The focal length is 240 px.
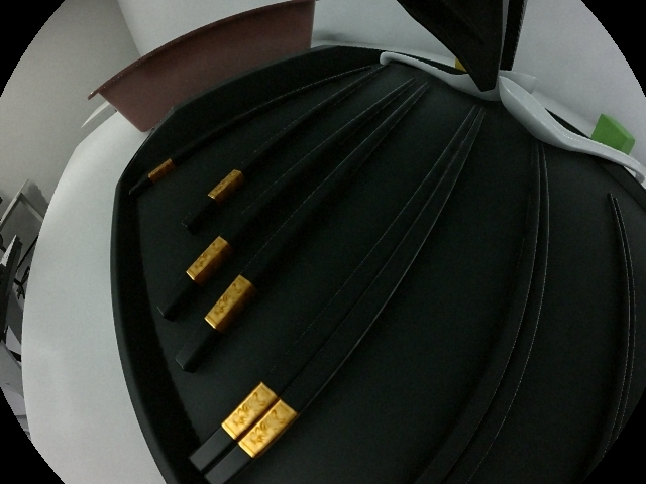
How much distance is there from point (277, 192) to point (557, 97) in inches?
13.18

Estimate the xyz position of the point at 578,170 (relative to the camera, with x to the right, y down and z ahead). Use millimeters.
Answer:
(165, -46, 90)

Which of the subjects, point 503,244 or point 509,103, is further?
point 509,103

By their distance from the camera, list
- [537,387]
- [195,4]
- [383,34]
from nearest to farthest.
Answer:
[537,387]
[383,34]
[195,4]

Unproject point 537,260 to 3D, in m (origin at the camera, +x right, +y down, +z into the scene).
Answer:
(0.077, 0.007, 0.064)

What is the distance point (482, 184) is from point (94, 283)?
0.220 meters

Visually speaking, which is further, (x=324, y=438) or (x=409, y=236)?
(x=409, y=236)

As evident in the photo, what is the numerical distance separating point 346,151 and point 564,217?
11.7cm

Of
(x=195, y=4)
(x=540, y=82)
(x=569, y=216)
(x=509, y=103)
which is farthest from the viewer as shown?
(x=195, y=4)

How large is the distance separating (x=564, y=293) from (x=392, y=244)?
7.4 centimetres

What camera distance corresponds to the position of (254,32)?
0.625 feet

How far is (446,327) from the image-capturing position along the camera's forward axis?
64 millimetres

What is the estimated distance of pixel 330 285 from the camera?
0.257 ft

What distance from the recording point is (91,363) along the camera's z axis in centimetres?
7.2

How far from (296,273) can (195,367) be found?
0.048m

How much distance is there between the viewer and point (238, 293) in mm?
73

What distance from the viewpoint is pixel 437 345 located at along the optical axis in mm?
62

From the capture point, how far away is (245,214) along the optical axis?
0.093 m

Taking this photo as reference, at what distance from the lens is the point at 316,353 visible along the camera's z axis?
61 millimetres

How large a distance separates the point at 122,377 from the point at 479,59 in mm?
250

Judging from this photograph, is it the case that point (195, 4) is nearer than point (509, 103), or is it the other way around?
point (509, 103)

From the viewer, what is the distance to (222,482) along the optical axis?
3.9 cm

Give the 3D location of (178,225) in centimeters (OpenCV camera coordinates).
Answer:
(-7.3, -0.8, 10.7)
